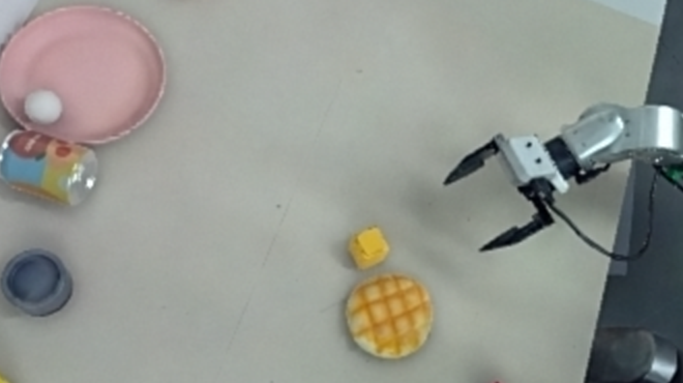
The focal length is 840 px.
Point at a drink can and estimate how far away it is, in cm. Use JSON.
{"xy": [44, 154], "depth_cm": 92.6}
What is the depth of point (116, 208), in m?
0.984
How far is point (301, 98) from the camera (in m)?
1.083
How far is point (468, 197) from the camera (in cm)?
106.6
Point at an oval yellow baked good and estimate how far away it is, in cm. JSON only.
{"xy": [396, 330], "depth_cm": 94.3}
